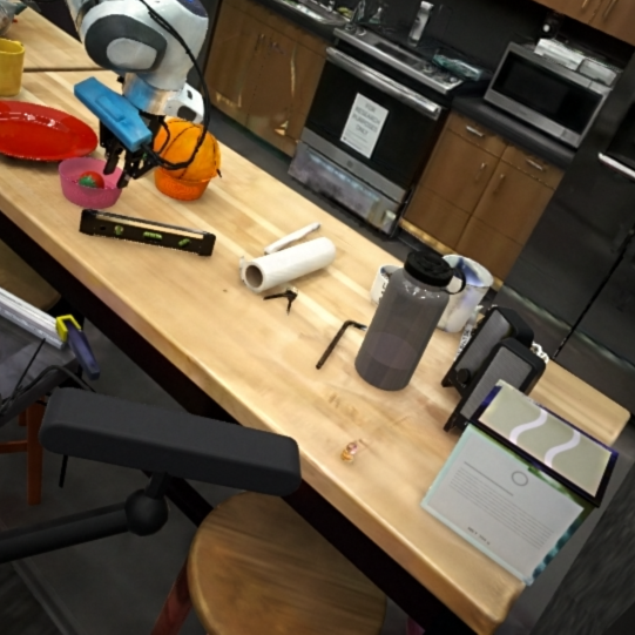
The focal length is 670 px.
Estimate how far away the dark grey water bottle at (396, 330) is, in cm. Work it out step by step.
Actual span: about 9.1 cm
Opposite edges: (372, 318), (427, 345)
Span in pixels = sqrt((427 - 372)^2 + (345 - 318)^2) = 61 px
Distance from the camera = focal length * actual span / span in pixels = 670 * 9.1 / 61 = 100.0 cm
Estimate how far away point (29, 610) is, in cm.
155.7
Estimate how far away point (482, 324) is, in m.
1.027
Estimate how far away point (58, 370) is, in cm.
94.5
